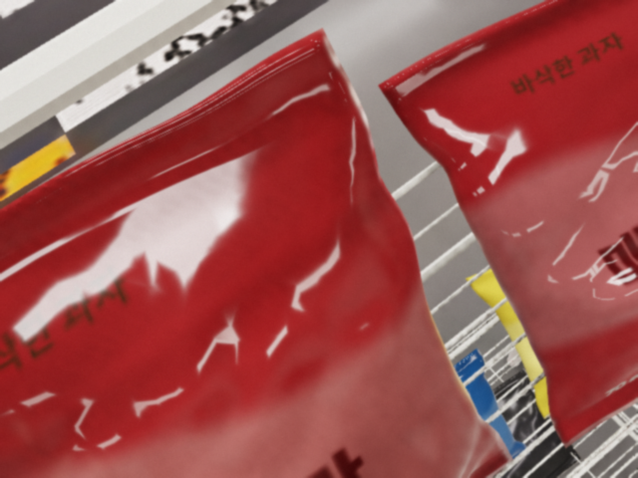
> depth from camera for point column 378, row 474
Approximately 0.170 metres
> At what distance from the camera does point column 146, row 119 appear?
Approximately 1.360 metres
> Please compute the straight-line distance between point column 404, row 370 and point column 336, row 280.
Approximately 0.043 metres
> depth from camera for point column 155, row 147
Approximately 0.132 metres
> For this image, determine the depth of point column 336, row 280.
Approximately 0.149 metres
> how far away is point column 237, row 354 from the camera in this shot
Approximately 0.144 metres
> Tell me the distance from the camera to point column 404, row 370.
Approximately 0.164 metres
